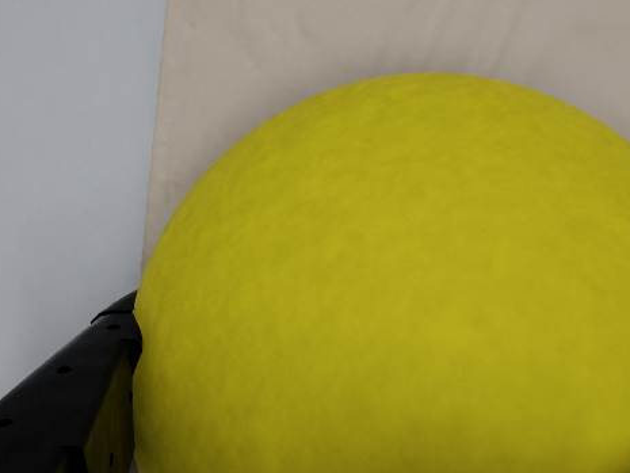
**Question:** As seen in the photo, which lies farther from the camera: pixel (178,3) or pixel (562,438)?
**Answer:** Pixel (178,3)

**Question:** As seen in the photo, which lies farther from the camera: pixel (332,194) or pixel (67,75)?
**Answer:** Pixel (67,75)

**Question:** As seen in the photo, which lies farther from the camera: pixel (313,346) or pixel (603,19)?
**Answer:** Pixel (603,19)

**Question:** What's the depth to pixel (575,324)? (Unit: meters)
**Answer:** 0.082 m

**Question:** So how far is pixel (332,194) from pixel (178,3)? (Unit: meters)
**Answer:** 0.072 m

**Question:** Estimate the distance that separates pixel (67,75) and pixel (603,19). (Unit: meters)
**Answer:** 0.100 m

